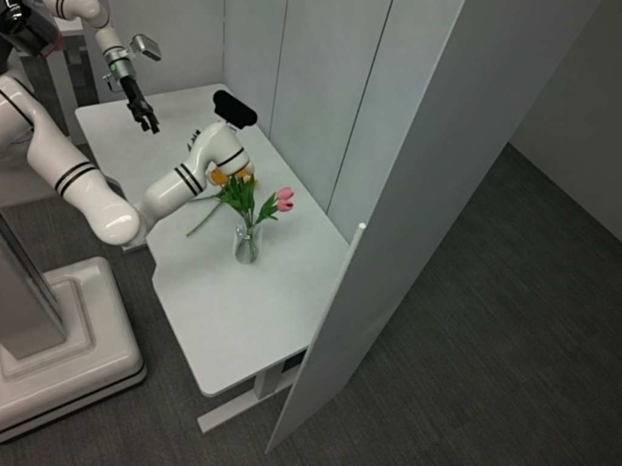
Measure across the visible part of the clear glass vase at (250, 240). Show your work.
Real size ≈ 7.8 cm
Edges: (233, 239), (261, 242)
Size in pixels = sqrt((261 - 233)^2 + (242 - 239)^2) = 28 px
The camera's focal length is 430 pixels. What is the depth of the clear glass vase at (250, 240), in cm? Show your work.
Distance = focal length * real size / size in pixels = 430 * 7.8 / 28 = 119.8 cm
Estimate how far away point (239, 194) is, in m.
1.186
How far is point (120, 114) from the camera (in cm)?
163.9
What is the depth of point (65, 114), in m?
2.349
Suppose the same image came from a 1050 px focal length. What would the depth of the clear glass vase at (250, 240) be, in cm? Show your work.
Distance = focal length * real size / size in pixels = 1050 * 7.8 / 28 = 292.5 cm
